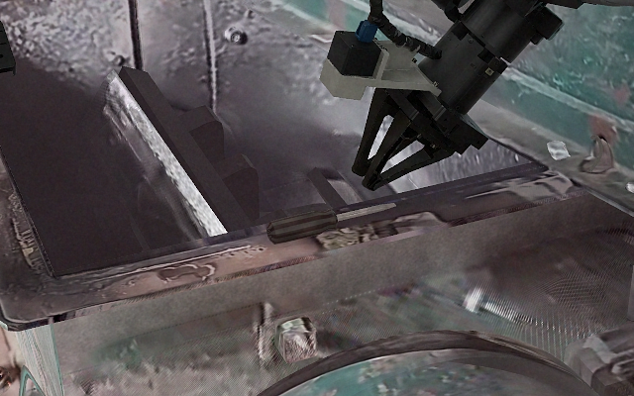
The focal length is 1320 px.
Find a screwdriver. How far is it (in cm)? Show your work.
Pixel: (277, 233)
Opposite edges: (267, 234), (395, 204)
Span in the image = sqrt((395 - 267)**2 + (234 - 204)**2) = 131 px
True span ~ 12.0 cm
Distance from the camera = focal length * true span / span in the image = 1320 * 12.0 / 131 = 120.9 cm
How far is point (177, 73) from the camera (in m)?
1.725
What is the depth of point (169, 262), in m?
1.109
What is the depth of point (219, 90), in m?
1.761
